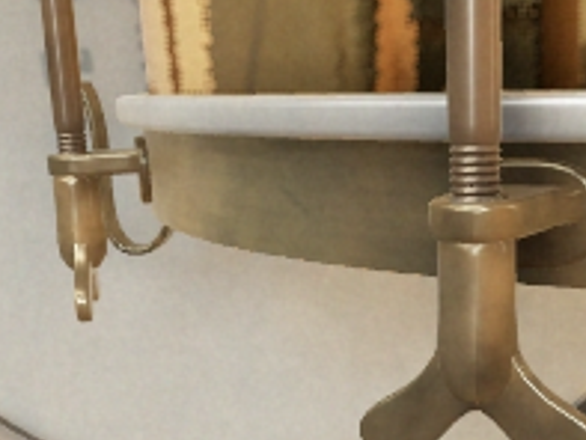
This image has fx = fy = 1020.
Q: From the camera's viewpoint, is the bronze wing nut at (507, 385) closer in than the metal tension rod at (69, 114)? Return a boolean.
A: True
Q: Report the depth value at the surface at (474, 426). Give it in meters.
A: The surface at (474, 426) sits about 0.435 m away.
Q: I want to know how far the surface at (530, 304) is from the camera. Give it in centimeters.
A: Somewhere near 44.9 cm.
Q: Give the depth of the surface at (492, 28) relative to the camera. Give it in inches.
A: About 4.7 in from the camera.
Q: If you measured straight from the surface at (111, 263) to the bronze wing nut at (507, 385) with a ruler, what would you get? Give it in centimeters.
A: About 23.5 cm, straight-line.
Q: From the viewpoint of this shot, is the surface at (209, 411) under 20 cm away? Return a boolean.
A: False
